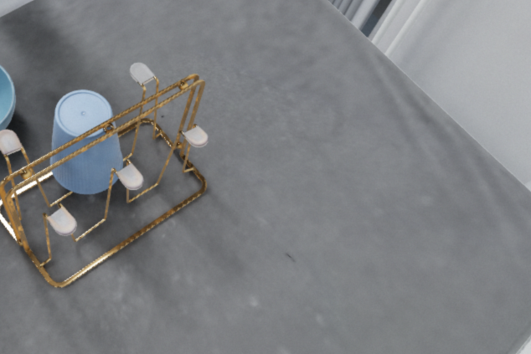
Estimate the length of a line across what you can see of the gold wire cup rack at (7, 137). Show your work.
Physical size ≈ 25.2 cm
Edges: (5, 227), (202, 93)
Apparent size = √((202 - 5)² + (227 - 93)²) = 238 px
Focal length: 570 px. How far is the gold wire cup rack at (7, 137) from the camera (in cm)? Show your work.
Distance = focal length · physical size / apparent size = 570 · 25.2 / 238 = 60.4 cm
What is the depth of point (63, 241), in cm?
67.2
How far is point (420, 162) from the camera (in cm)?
81.1
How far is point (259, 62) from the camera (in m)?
0.83
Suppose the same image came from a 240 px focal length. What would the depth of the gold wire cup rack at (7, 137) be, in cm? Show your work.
Distance = focal length · physical size / apparent size = 240 · 25.2 / 238 = 25.4 cm
